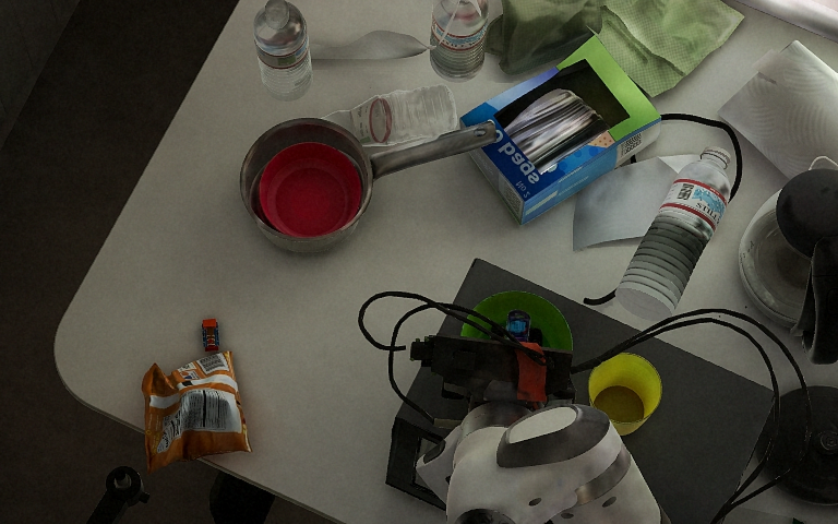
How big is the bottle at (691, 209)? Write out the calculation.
Real size: about 22.7 cm
Endpoints: (637, 316), (722, 148)
Size in pixels = sqrt((722 - 637)^2 + (316 - 148)^2) = 188 px
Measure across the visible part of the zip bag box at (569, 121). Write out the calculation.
Real size: about 20.5 cm
Endpoints: (484, 175), (633, 83)
Size in pixels = sqrt((633 - 484)^2 + (175 - 83)^2) = 175 px
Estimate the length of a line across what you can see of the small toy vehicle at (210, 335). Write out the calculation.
Real size: about 3.8 cm
Endpoints: (210, 318), (210, 351)
Size in pixels = 351 - 318 = 33 px
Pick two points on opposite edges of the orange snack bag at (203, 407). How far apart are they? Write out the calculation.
Real size: about 11.2 cm
Endpoints: (145, 420), (240, 400)
Size in pixels = sqrt((240 - 145)^2 + (420 - 400)^2) = 97 px
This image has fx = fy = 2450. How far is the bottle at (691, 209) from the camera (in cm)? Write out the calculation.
Depth = focal length * real size / size in pixels = 2450 * 22.7 / 188 = 295.8 cm
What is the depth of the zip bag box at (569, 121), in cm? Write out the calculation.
Depth = focal length * real size / size in pixels = 2450 * 20.5 / 175 = 287.0 cm
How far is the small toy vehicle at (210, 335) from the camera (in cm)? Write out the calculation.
Depth = focal length * real size / size in pixels = 2450 * 3.8 / 33 = 282.1 cm
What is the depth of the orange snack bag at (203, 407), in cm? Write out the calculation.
Depth = focal length * real size / size in pixels = 2450 * 11.2 / 97 = 282.9 cm
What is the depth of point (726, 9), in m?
2.98
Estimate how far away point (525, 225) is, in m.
2.90
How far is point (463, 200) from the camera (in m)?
2.90
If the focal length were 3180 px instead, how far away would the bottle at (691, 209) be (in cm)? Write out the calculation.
Depth = focal length * real size / size in pixels = 3180 * 22.7 / 188 = 384.0 cm
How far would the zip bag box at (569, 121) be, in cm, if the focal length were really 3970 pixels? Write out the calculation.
Depth = focal length * real size / size in pixels = 3970 * 20.5 / 175 = 465.1 cm
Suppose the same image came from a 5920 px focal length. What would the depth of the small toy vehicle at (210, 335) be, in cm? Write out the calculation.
Depth = focal length * real size / size in pixels = 5920 * 3.8 / 33 = 681.7 cm
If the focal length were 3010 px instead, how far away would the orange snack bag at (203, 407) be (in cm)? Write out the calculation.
Depth = focal length * real size / size in pixels = 3010 * 11.2 / 97 = 347.5 cm
